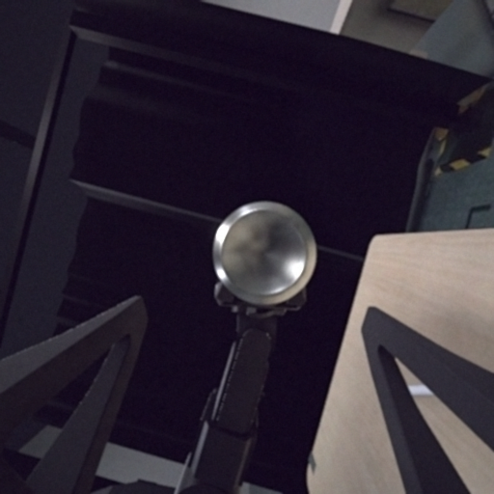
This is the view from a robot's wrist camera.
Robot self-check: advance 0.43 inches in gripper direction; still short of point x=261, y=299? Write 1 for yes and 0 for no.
1
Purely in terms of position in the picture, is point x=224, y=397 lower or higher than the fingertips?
lower
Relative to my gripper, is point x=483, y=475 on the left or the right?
right
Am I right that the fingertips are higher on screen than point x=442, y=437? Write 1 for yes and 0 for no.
1
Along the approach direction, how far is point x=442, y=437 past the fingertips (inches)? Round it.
3
